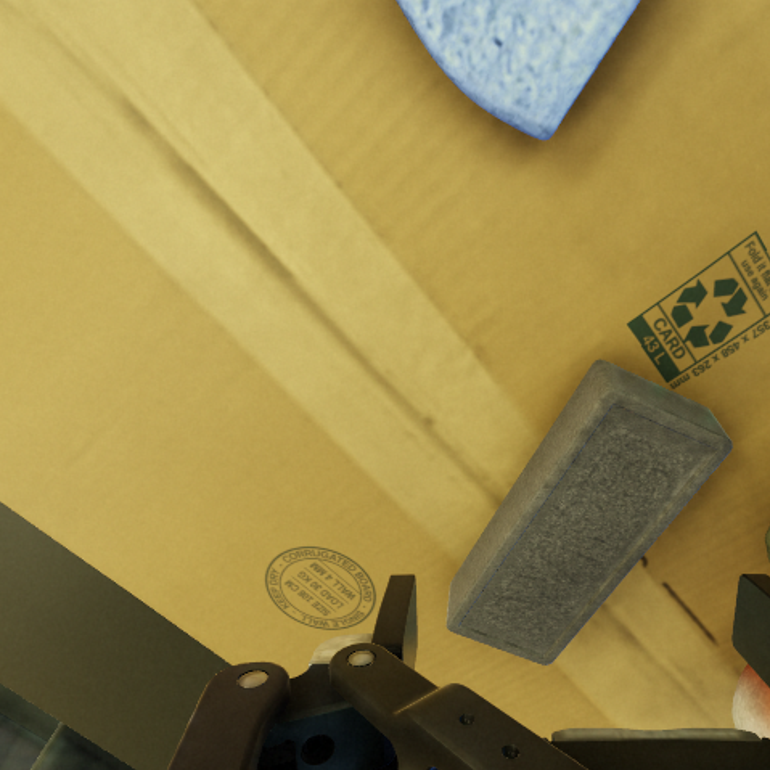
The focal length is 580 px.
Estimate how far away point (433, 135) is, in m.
0.182
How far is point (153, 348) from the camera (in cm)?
22.0
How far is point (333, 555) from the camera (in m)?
0.267
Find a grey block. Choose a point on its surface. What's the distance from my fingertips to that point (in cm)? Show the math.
Where the fingertips would meet: pixel (567, 584), depth ≈ 16.9 cm
Grey block: pixel (582, 532), depth ≈ 21.9 cm
Ahead = object depth − fingertip depth = 21.9 − 16.9 = 5.0 cm
Right of the fingertips ≈ 1.5 cm
Down from the fingertips ≈ -0.8 cm
Straight-line distance = √(ahead² + right² + down²) = √(5.0² + 1.5² + (-0.8)²) = 5.3 cm
